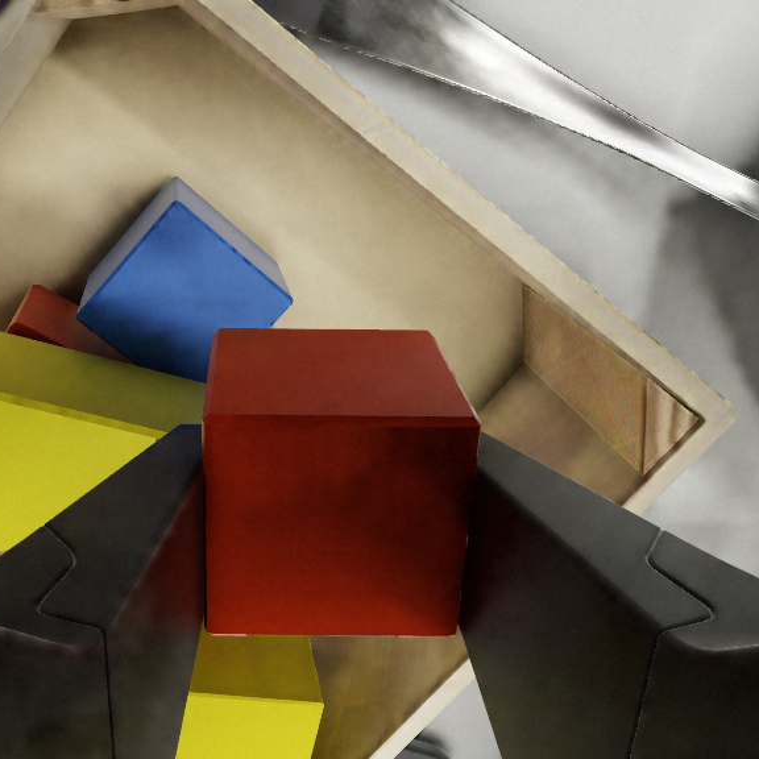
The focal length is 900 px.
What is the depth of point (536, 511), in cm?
8.2
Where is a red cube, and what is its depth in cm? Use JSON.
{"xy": [372, 427], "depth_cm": 9.0}
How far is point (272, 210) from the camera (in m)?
0.188
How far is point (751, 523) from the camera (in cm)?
23.5
